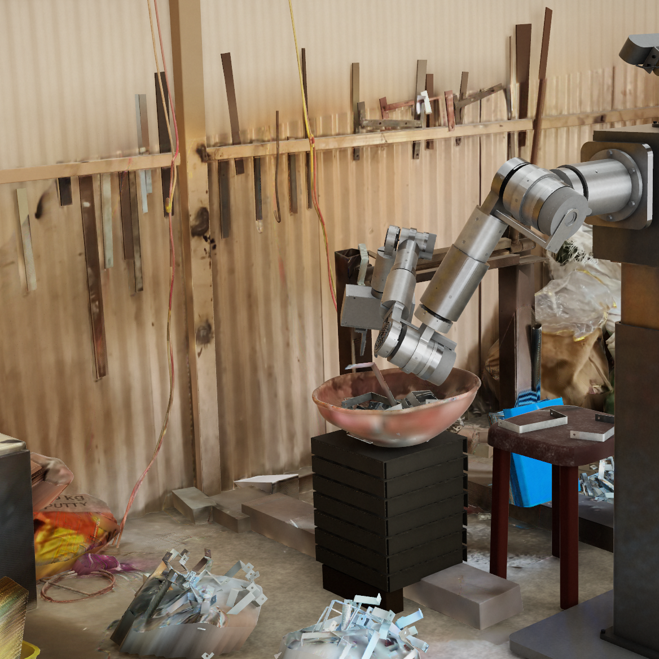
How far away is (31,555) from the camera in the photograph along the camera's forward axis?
323.0 centimetres

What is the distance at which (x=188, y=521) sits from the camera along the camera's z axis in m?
3.82

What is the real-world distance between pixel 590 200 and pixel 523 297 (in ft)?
3.96

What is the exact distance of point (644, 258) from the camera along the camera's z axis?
2602 mm

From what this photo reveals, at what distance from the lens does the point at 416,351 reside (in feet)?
8.29

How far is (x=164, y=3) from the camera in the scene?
366.5 centimetres

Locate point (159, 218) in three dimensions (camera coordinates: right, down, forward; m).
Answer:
(-0.477, -0.311, 3.756)

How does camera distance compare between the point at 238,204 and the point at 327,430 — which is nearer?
the point at 238,204

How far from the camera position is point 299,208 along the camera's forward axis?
4.08 metres

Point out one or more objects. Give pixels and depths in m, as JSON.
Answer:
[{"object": "black slatted box", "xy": [355, 480], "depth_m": 3.135}, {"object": "low stool", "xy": [568, 455], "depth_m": 3.033}]

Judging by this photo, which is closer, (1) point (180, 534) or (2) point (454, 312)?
(2) point (454, 312)

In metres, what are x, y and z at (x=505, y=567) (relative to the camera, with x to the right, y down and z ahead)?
(0.433, 0.587, 3.299)

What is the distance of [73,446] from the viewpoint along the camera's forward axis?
3688 mm

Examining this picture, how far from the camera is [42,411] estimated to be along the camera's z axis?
3.62 meters

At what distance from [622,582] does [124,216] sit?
1670mm

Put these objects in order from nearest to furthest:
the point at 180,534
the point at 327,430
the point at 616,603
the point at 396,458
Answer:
1. the point at 616,603
2. the point at 396,458
3. the point at 180,534
4. the point at 327,430

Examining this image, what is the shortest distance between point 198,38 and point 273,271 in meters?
0.74

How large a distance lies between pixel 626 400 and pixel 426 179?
179.6 cm
